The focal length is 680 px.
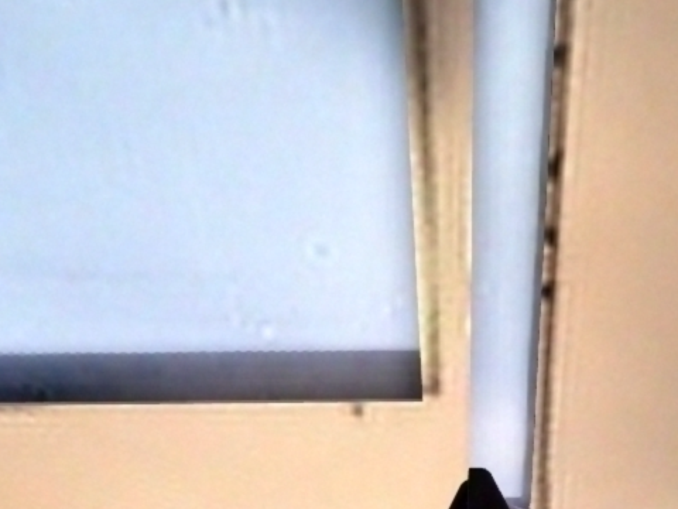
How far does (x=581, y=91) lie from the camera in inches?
6.03

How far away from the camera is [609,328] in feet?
0.564

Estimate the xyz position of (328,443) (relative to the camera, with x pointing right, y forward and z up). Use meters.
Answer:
(-0.002, 0.200, -0.056)

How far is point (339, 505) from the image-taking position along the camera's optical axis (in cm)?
20.8

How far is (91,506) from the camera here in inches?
8.79

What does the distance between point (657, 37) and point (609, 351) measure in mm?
80

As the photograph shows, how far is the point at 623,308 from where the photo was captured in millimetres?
169

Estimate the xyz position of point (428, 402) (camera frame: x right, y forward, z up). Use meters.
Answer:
(0.026, 0.190, -0.042)

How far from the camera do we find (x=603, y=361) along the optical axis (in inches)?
6.91

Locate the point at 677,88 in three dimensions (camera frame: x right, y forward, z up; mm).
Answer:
(78, 149, 38)

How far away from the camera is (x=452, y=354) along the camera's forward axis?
183 millimetres

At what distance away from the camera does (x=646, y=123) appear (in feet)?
0.501

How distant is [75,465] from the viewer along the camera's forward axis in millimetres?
218
